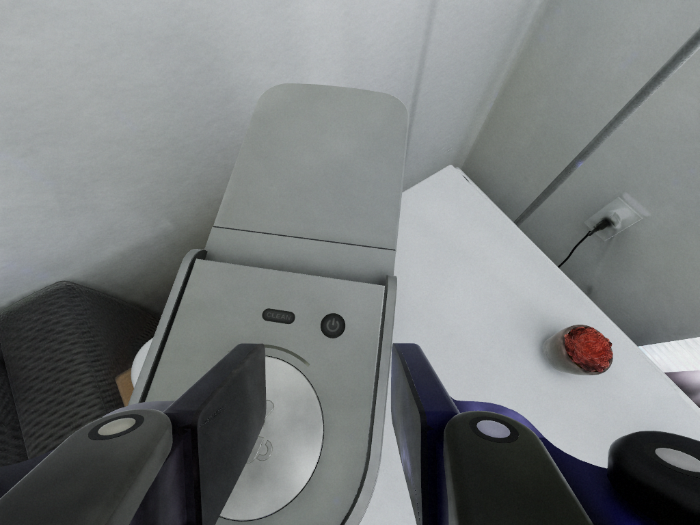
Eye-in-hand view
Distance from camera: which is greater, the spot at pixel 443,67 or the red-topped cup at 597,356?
spot at pixel 443,67

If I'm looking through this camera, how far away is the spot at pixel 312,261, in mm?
176

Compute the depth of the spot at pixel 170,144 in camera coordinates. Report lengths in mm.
462

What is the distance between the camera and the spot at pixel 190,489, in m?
0.049

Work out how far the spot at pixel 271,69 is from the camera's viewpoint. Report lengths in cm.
45.4

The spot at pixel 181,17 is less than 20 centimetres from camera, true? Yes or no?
no

